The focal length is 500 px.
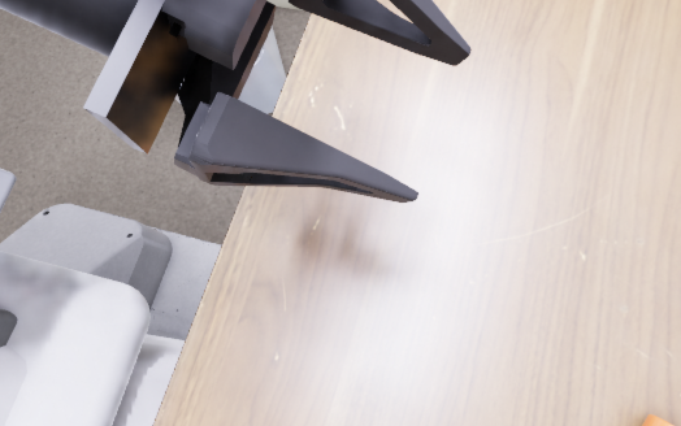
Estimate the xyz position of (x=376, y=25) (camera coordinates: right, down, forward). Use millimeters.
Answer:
(15, -75, 199)

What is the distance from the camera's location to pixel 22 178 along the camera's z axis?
148.9 centimetres

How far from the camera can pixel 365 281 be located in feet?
1.105

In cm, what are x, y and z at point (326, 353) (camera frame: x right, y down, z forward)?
(-0.8, 9.1, 32.8)

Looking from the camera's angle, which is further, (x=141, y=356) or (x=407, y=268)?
(x=141, y=356)

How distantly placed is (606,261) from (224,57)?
27.0 cm

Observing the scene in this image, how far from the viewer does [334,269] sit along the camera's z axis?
34.3 cm

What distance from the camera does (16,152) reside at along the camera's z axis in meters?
1.519

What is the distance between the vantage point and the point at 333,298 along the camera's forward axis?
13.31 inches

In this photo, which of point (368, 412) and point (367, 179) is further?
point (368, 412)

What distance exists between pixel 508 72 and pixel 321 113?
0.143 metres

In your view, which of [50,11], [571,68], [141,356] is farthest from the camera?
[141,356]

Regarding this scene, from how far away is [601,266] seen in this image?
0.309m

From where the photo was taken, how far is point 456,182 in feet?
1.128

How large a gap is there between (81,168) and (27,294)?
1.040 meters

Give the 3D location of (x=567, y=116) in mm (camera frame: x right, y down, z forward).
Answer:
(162, -69, 342)

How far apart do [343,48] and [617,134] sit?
8.37 inches

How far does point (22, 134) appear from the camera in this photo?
60.40 inches

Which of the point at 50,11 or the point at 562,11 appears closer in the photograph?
the point at 50,11

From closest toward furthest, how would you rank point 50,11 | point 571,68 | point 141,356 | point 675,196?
1. point 50,11
2. point 675,196
3. point 571,68
4. point 141,356

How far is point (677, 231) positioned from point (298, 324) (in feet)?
0.835

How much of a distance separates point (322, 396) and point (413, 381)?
0.058 meters

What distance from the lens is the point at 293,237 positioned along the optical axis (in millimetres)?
356
